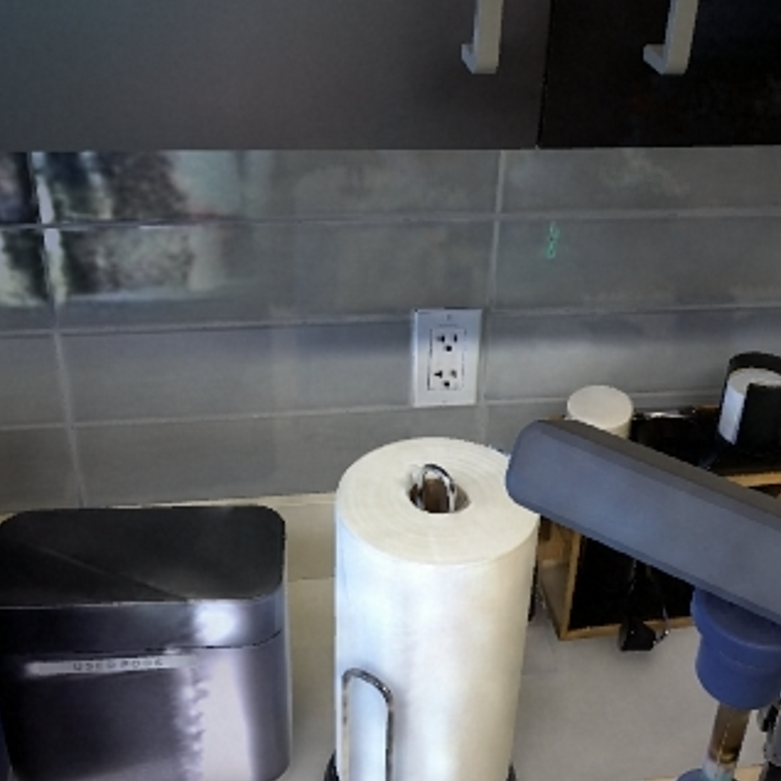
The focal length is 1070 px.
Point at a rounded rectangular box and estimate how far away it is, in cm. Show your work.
Position in the image: (182, 693)
Edges: (5, 735), (292, 686)
Size in the image = √((292 − 5)² + (735 − 686)²) = 291 px
Actual size ≈ 23.2 cm
Depth = focal length × actual size ÷ size in the image = 1070 × 23.2 ÷ 291 = 85.3 cm
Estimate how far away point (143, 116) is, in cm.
55.5
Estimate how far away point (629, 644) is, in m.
1.07
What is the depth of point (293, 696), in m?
1.02
